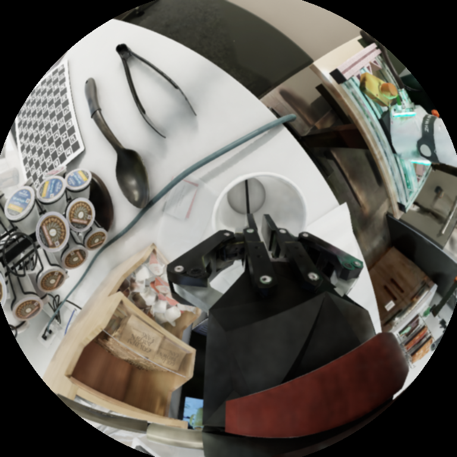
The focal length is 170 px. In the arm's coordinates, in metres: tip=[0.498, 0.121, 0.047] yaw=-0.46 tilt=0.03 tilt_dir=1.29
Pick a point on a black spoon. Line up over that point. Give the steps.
Black spoon: at (127, 170)
Going straight down, the gripper lands at: (248, 202)
Error right in the image ≈ -0.199 m
Error up in the image ≈ 0.054 m
Image right, in the arm's axes = (cos(yaw), sin(yaw)) = (cos(-0.46), sin(-0.46)) = (0.896, -0.444)
Image up, in the arm's axes = (-sin(yaw), cos(yaw)) = (0.444, 0.896)
Move = error right · image right + error up · image up = -0.199 · (0.896, -0.444) + 0.054 · (0.444, 0.896) = (-0.154, 0.137) m
Target = tip + move = (0.498, 0.121) + (-0.154, 0.137) = (0.344, 0.258) m
Distance to move = √((-0.154)² + 0.137²) = 0.206 m
Lined up already (within 0.02 m)? 0.206 ≥ 0.02, so no
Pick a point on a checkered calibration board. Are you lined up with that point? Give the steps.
Checkered calibration board: at (60, 149)
Going straight down, the gripper lands at: (248, 202)
Error right in the image ≈ -0.370 m
Error up in the image ≈ 0.127 m
Image right, in the arm's axes = (cos(yaw), sin(yaw)) = (cos(-0.46), sin(-0.46)) = (0.896, -0.444)
Image up, in the arm's axes = (-sin(yaw), cos(yaw)) = (0.444, 0.896)
Move = error right · image right + error up · image up = -0.370 · (0.896, -0.444) + 0.127 · (0.444, 0.896) = (-0.275, 0.278) m
Target = tip + move = (0.498, 0.121) + (-0.275, 0.278) = (0.223, 0.399) m
Distance to move = √((-0.275)² + 0.278²) = 0.391 m
Lined up (within 0.02 m)? 0.391 ≥ 0.02, so no
